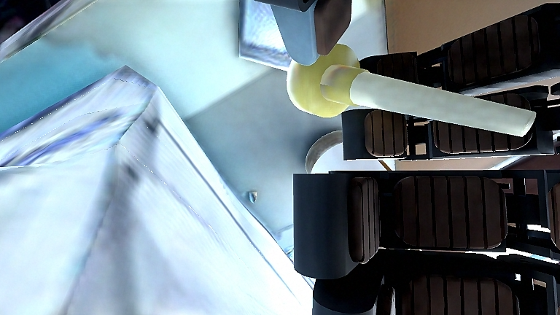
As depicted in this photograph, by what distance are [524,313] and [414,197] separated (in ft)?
0.14

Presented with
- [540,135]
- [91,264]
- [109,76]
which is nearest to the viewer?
[91,264]

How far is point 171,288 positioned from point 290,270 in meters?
0.24

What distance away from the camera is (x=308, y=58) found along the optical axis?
84mm

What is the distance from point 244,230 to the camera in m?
0.19

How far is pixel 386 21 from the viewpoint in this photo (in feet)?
0.61

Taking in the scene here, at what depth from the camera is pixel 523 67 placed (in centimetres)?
7.7

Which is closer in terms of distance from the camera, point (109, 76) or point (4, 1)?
point (109, 76)

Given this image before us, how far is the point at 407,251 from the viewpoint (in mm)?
74

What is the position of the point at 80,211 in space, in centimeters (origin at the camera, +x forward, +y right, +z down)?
(6.3, -5.3, 1.4)

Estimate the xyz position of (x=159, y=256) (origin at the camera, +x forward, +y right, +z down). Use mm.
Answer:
(76, -38, 31)

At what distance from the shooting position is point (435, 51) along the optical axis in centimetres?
10.1

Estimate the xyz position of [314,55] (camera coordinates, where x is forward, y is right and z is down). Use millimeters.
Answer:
(82, 12, -35)

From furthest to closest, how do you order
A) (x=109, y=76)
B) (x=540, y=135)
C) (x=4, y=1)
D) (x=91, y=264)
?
1. (x=4, y=1)
2. (x=109, y=76)
3. (x=540, y=135)
4. (x=91, y=264)

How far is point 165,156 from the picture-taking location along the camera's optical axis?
110 mm

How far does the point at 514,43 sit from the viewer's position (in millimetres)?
79

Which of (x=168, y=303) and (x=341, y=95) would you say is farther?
(x=341, y=95)

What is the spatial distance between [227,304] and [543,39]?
15.0 cm

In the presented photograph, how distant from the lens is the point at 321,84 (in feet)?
0.32

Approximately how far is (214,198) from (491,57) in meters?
0.14

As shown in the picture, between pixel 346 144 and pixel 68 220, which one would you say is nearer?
pixel 68 220

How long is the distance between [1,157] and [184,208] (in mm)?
99

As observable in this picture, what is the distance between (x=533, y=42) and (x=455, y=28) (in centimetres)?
17.3
